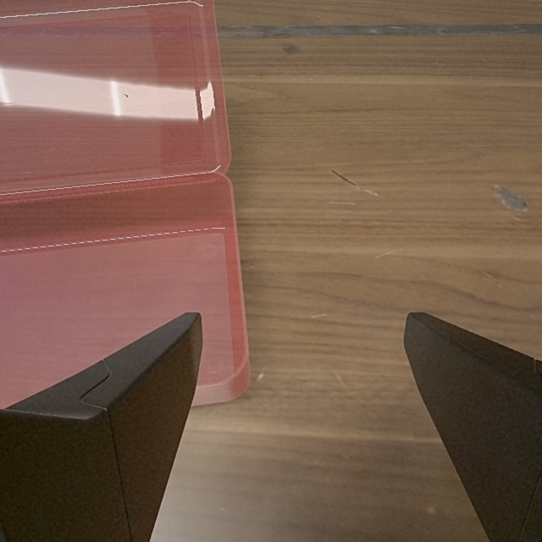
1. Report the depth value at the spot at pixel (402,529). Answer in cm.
16.7
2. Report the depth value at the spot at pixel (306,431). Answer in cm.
18.8
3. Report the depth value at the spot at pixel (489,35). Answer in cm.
36.8
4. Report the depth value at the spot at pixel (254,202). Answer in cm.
26.5
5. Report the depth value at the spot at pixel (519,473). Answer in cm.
6.6
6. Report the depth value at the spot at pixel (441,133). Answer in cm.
29.8
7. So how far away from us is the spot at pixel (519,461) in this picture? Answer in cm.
6.6
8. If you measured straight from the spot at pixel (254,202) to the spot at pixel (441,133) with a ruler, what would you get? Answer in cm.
15.6
